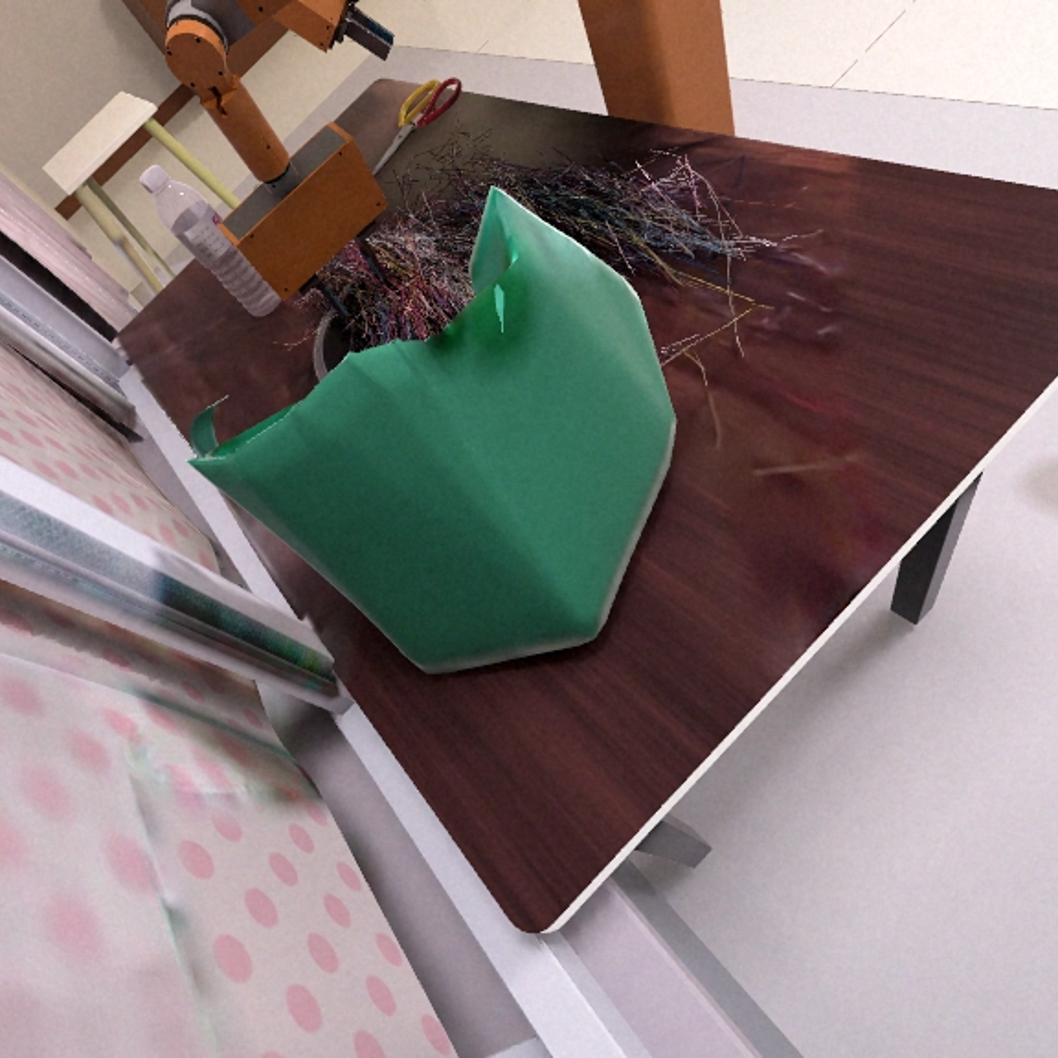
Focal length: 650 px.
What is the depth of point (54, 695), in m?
0.37
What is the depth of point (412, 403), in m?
0.36
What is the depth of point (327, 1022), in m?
0.33
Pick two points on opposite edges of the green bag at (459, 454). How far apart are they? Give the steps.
Actual span: about 30.9 cm
Edges: (338, 591), (618, 275)
Span in the image = sqrt((618 - 338)^2 + (591 - 275)^2) = 422 px
